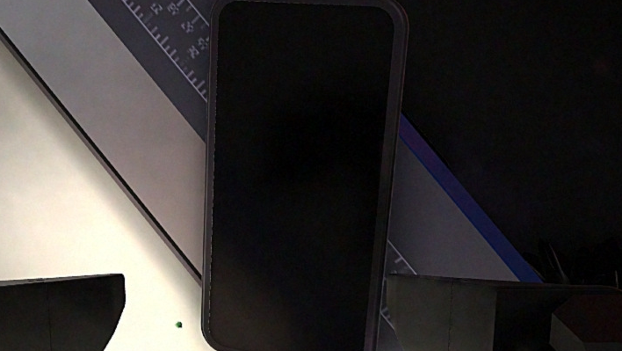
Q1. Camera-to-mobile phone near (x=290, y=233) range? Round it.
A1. 25cm

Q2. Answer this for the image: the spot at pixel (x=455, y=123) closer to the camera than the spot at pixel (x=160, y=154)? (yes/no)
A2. No

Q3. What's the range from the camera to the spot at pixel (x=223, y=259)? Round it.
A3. 26cm

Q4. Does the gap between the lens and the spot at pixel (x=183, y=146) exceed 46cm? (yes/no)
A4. No

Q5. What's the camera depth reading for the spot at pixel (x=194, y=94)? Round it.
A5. 26cm

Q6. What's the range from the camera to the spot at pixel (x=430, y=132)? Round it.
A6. 98cm

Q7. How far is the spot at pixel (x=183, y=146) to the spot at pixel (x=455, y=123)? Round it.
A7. 77cm

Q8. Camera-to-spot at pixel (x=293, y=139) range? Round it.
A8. 24cm

